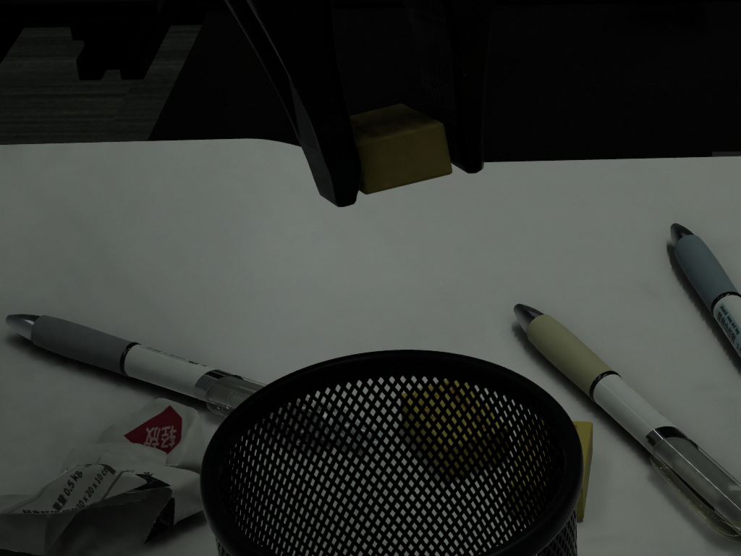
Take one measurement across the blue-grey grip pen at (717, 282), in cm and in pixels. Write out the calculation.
True span ~ 1.1 cm
Opposite edges: (699, 295), (728, 276)
Apparent span = sqrt((728 - 699)**2 + (295 - 276)**2) = 35 px
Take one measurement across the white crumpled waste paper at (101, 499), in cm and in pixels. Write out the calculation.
True span ~ 6.5 cm
Opposite edges: (15, 551), (203, 439)
Apparent span = sqrt((203 - 15)**2 + (551 - 439)**2) = 219 px
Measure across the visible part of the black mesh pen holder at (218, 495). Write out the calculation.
True span ~ 8.2 cm
Opposite edges: (204, 452), (582, 452)
Apparent span = 582 - 204 = 378 px
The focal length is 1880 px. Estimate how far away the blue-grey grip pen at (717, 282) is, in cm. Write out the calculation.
Distance from the camera = focal length * true span / apparent span = 1880 * 1.1 / 35 = 59.1 cm
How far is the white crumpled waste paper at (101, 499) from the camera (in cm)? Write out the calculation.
Distance from the camera = focal length * true span / apparent span = 1880 * 6.5 / 219 = 55.8 cm
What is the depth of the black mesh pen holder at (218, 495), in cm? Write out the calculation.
Distance from the camera = focal length * true span / apparent span = 1880 * 8.2 / 378 = 40.8 cm
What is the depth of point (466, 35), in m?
0.415
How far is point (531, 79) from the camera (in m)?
0.862
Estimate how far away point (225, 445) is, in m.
0.417
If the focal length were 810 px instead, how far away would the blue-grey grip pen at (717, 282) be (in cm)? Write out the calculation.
Distance from the camera = focal length * true span / apparent span = 810 * 1.1 / 35 = 25.5 cm
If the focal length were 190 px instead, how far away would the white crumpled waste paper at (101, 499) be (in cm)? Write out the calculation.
Distance from the camera = focal length * true span / apparent span = 190 * 6.5 / 219 = 5.6 cm
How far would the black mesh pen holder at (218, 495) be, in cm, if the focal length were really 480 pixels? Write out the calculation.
Distance from the camera = focal length * true span / apparent span = 480 * 8.2 / 378 = 10.4 cm
